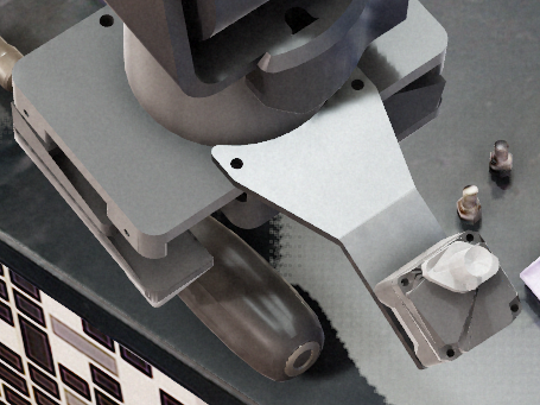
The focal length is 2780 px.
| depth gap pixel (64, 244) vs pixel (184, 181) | 14.4 centimetres |
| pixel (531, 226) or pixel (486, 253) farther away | pixel (531, 226) |
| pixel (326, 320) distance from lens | 84.5 centimetres |
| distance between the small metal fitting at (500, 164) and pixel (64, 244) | 13.8 centimetres |
